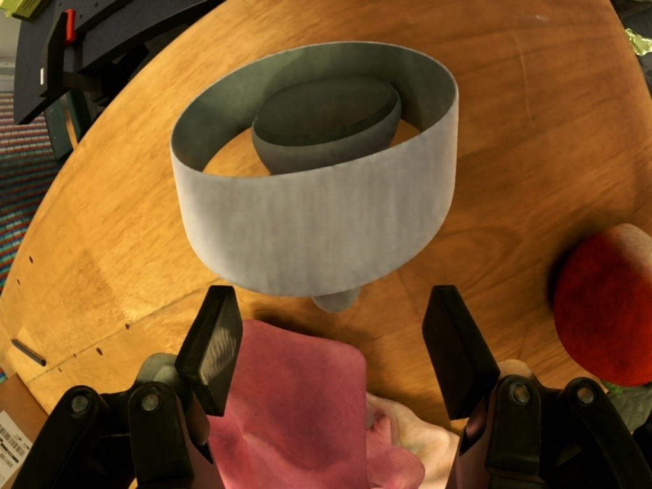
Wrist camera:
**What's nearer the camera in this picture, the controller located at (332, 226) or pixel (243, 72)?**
The controller located at (332, 226)

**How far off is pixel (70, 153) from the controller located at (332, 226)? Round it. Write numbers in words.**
One hundred sixty-seven centimetres

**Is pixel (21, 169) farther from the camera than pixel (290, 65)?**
Yes

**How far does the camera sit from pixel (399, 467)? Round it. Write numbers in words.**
Fourteen centimetres

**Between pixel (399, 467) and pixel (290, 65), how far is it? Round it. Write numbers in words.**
Twenty-two centimetres

